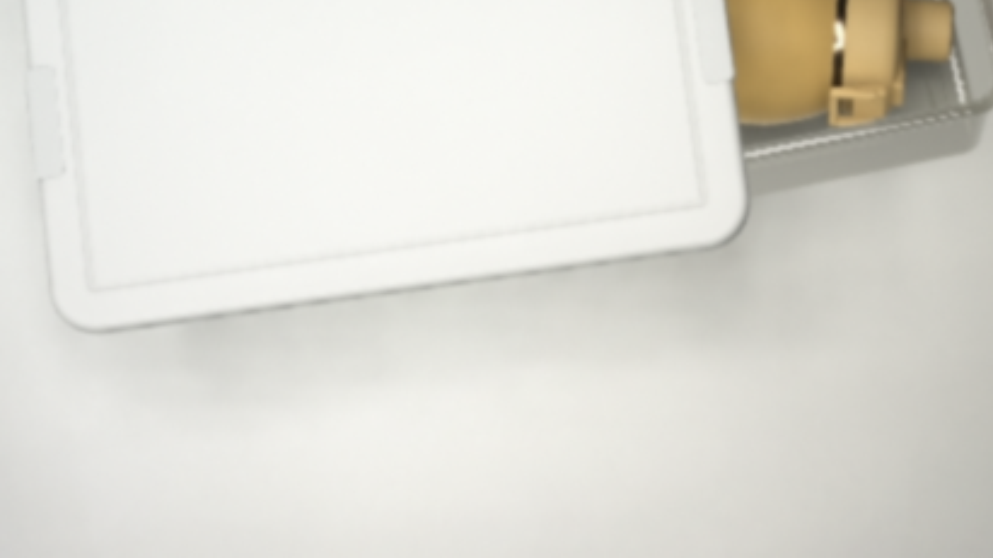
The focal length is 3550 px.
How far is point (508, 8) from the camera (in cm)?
165.0
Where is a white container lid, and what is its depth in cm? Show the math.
Pixel: (184, 73)
Edges: (29, 125), (729, 29)
Apparent size = √((729 - 29)² + (125 - 29)²) = 707 px
Physical size ≈ 33.2 cm
Depth = focal length × physical size / apparent size = 3550 × 33.2 / 707 = 166.7 cm
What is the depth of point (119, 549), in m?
1.738
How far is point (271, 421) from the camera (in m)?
1.746
